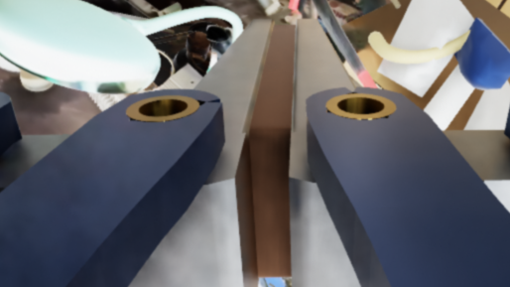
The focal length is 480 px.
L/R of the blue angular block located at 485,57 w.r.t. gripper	right
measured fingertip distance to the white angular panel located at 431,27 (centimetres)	41.3
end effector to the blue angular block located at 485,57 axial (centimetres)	31.1
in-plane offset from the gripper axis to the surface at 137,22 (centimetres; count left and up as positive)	[+10.8, -3.6]
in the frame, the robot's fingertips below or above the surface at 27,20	below
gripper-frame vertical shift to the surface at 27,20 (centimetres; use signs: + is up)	-1.8
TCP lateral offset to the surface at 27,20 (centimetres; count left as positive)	+13.5
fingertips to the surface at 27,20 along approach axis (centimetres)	15.1
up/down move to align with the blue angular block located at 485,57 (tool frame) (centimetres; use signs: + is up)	-8.4
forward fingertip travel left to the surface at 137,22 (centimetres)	23.4
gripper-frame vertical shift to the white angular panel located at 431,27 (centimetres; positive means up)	-7.3
